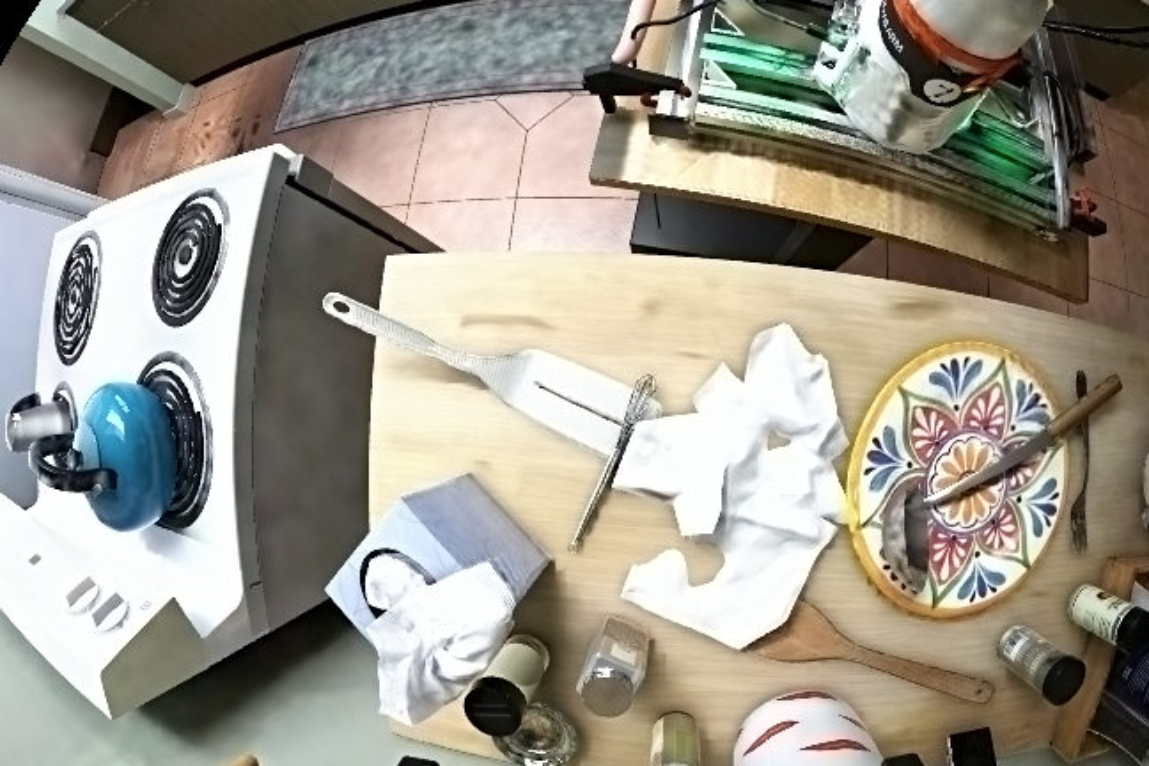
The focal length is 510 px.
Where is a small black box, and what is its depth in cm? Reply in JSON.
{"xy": [974, 749], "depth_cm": 41.3}
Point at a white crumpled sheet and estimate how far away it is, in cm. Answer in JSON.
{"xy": [756, 486], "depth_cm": 43.6}
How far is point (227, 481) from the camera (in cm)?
46.0
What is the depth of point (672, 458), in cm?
44.0
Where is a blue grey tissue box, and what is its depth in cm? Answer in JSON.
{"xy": [440, 637], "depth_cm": 31.0}
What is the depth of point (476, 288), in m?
0.447
